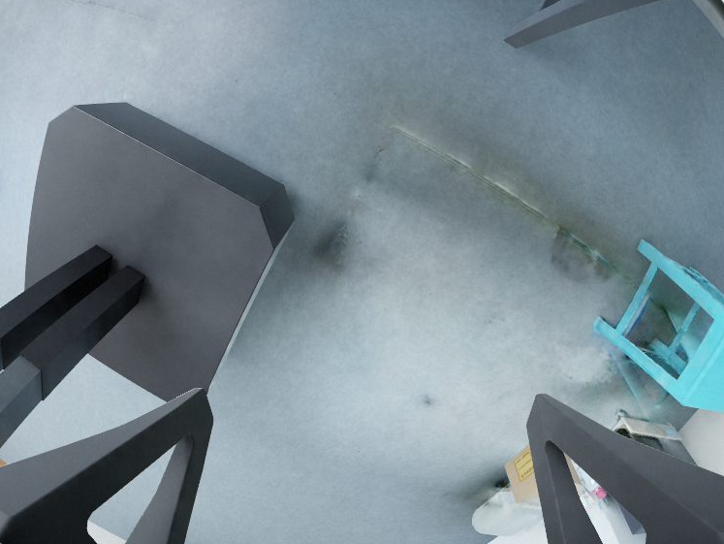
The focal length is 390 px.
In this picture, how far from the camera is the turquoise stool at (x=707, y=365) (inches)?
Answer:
Roughly 24.5 in from the viewpoint.
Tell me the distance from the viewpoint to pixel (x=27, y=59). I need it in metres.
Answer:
Roughly 0.743 m from the viewpoint.
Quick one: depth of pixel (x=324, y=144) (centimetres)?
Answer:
I'd estimate 87.2 cm.
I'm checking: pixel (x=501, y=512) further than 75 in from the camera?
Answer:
no
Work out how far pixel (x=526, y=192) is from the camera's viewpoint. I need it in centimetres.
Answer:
That's 90.1 cm.
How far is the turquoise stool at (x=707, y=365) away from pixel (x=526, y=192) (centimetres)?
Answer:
That's roughly 63.2 cm.
